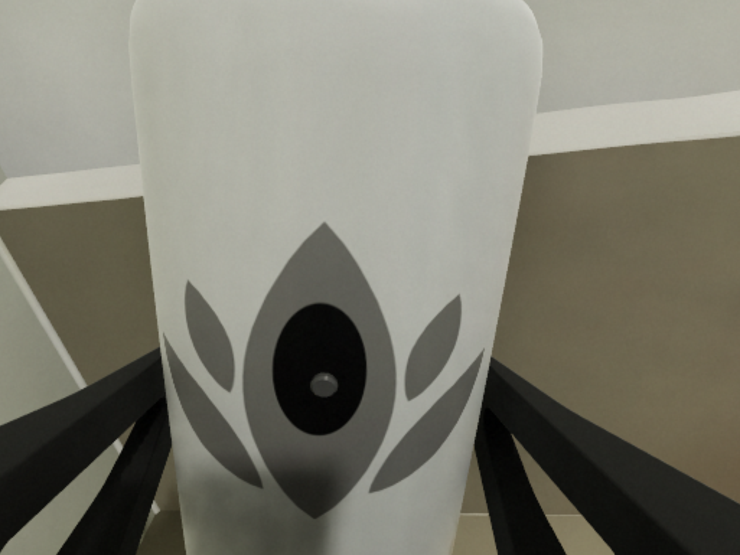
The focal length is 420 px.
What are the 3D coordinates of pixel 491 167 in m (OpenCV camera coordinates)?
(0.018, -0.017, 0.063)

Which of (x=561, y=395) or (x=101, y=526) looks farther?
(x=561, y=395)

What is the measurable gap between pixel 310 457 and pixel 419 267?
0.038 metres

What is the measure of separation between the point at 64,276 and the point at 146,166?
12.6 centimetres

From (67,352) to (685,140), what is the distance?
242 mm

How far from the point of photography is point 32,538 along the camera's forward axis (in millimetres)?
160

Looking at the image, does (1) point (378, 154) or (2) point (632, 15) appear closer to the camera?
(1) point (378, 154)

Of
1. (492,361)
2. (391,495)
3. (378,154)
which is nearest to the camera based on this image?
(378,154)

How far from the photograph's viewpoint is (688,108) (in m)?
0.133

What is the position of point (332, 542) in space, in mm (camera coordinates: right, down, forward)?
(-7, 50, 80)

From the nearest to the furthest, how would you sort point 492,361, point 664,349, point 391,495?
point 391,495 < point 492,361 < point 664,349

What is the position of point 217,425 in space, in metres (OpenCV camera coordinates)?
(-0.027, 0.026, 0.073)

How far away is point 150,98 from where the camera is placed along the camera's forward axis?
59 millimetres

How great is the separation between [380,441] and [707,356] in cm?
15.3

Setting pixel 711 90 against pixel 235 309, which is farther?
pixel 711 90

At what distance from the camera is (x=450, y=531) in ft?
0.321

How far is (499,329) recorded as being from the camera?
6.29 inches

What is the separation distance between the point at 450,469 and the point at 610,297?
3.94 inches

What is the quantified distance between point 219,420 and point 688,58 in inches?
6.59

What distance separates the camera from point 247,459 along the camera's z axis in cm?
7.3

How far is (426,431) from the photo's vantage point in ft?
0.246

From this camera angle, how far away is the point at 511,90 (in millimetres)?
60

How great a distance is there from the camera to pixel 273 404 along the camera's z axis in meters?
0.068
